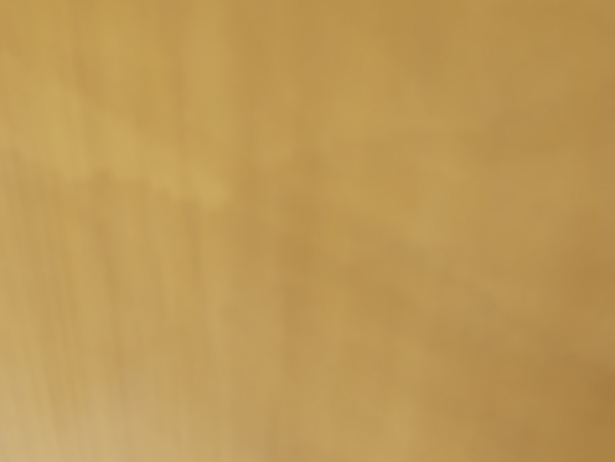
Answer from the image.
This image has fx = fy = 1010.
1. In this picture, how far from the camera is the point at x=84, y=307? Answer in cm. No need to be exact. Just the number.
13
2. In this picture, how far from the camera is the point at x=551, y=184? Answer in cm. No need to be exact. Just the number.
7
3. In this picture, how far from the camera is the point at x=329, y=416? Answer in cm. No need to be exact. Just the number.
11
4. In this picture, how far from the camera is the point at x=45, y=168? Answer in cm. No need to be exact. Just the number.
12
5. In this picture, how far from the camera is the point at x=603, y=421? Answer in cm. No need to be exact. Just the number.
8
